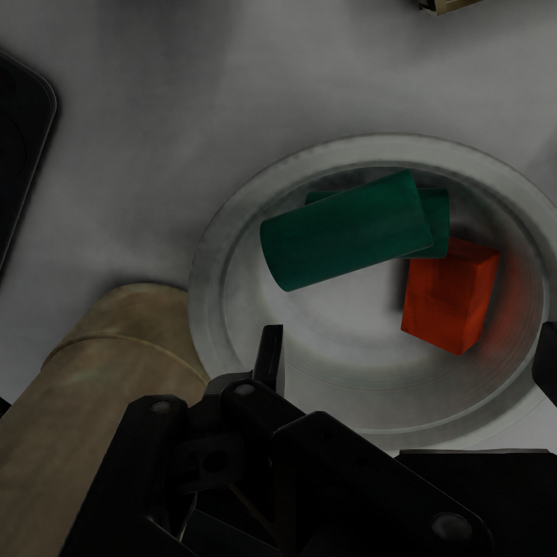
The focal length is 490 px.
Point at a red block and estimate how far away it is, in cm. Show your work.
Position in the image: (436, 287)
Edge pixels: (433, 345), (460, 239)
Size in pixels = √((460 - 433)² + (345 - 239)²) = 109 px
Actual size ≈ 5.1 cm
Distance from the camera = focal length · actual size / size in pixels = 490 · 5.1 / 109 = 22.9 cm
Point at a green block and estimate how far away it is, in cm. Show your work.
Position in the image: (329, 229)
Edge pixels: (264, 258), (422, 206)
Size in pixels = √((422 - 264)² + (258 - 206)²) = 166 px
Actual size ≈ 5.9 cm
Distance from the camera = focal length · actual size / size in pixels = 490 · 5.9 / 166 = 17.4 cm
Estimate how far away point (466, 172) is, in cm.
15.7
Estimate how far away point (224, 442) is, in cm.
10.9
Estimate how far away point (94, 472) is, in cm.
16.8
